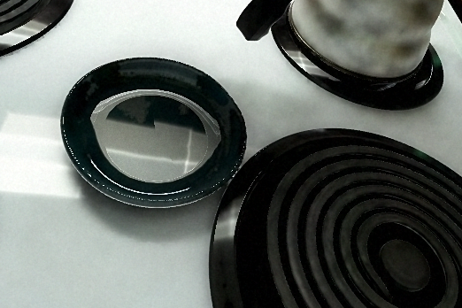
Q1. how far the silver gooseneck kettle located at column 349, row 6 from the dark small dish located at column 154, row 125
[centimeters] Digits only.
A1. 19.6

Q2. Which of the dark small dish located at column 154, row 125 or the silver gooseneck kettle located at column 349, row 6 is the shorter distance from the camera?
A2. dark small dish

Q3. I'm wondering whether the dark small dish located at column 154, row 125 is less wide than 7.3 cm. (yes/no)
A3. no

